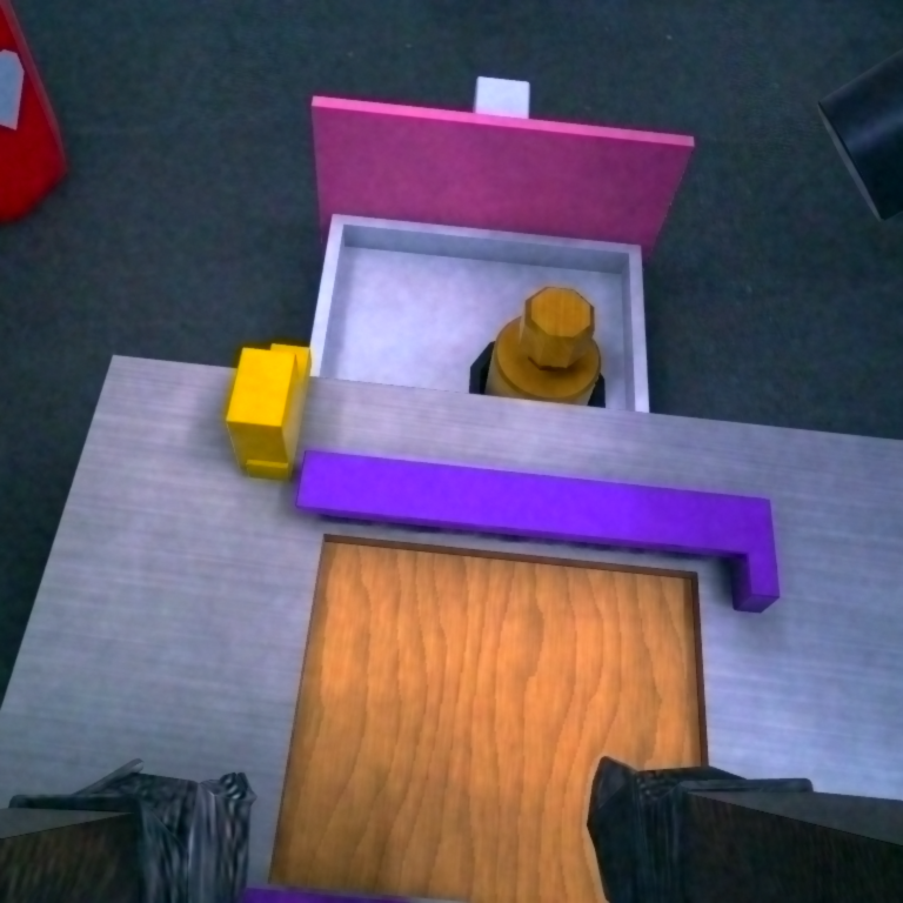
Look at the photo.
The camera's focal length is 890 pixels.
what's the in-plane offset to the surface at [891, 136] from the tool tip's line
Report lengths in inches.

right by 2.3, up by 3.2

whats the distance gripper tips -> the surface at [21, 564]
Report lengths in inches. Digits only.

7.7

L/R offset to the surface at [312, 778] from the tips (inches)?

left by 0.8

How far must the end effector move forward until its tips are level with the surface at [312, 778] (inches)? Digits only.

1.7

